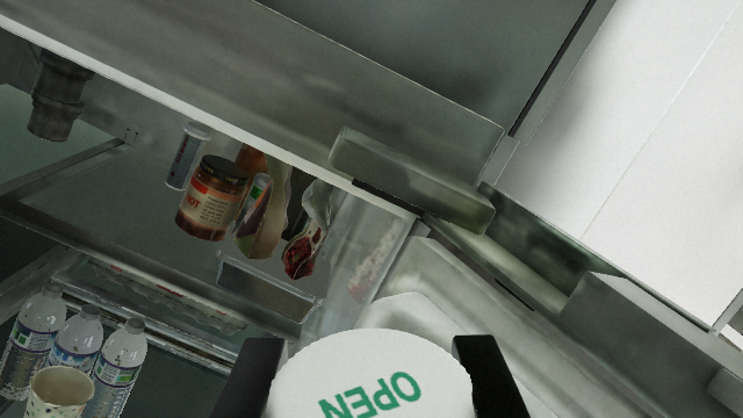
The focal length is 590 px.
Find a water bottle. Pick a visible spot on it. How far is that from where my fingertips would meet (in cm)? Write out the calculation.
Where the fingertips would meet: at (371, 384), depth: about 10.6 cm
Water bottle: at (79, 337), depth: about 87.2 cm
Ahead = object depth - fingertip depth = 87.2 - 10.6 = 76.6 cm
Right of the fingertips: about -43.0 cm
Down from the fingertips: about 15.7 cm
Distance = sqrt(ahead^2 + right^2 + down^2) = sqrt(76.6^2 + (-43.0)^2 + 15.7^2) = 89.2 cm
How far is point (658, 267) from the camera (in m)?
1.011
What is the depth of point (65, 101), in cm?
92.1
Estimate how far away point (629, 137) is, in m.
0.934
